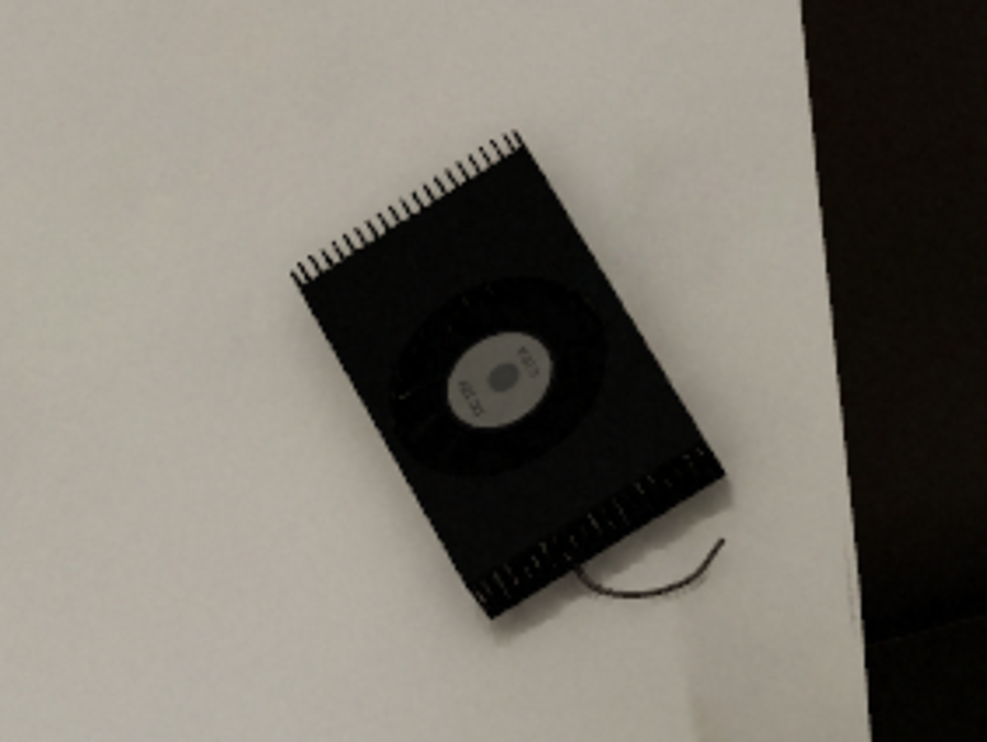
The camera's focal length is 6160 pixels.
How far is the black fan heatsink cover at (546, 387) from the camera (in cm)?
122.8
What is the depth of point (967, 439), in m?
1.71
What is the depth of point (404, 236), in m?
1.27
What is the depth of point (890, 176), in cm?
176.8
